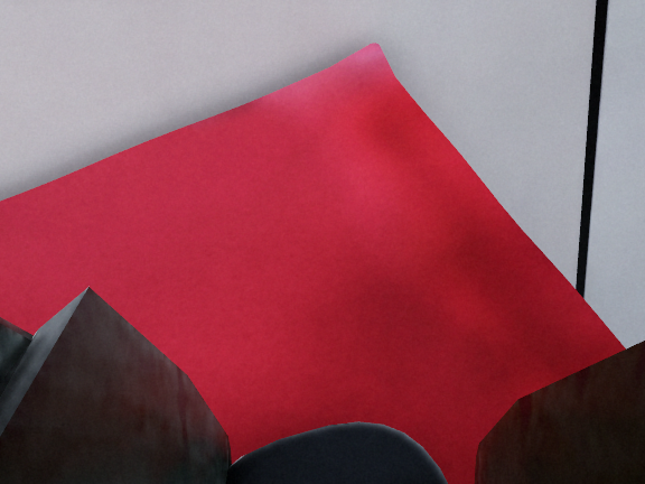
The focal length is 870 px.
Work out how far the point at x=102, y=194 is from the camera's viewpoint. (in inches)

I'd estimate 7.5in.

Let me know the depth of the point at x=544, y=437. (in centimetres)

Roughly 5.9cm.

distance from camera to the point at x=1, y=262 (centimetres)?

18.2cm from the camera.

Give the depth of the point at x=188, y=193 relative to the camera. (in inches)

Approximately 7.4in.

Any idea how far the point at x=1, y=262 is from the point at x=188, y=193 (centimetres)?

Looks like 4.1cm.

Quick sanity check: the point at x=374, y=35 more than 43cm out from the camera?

no

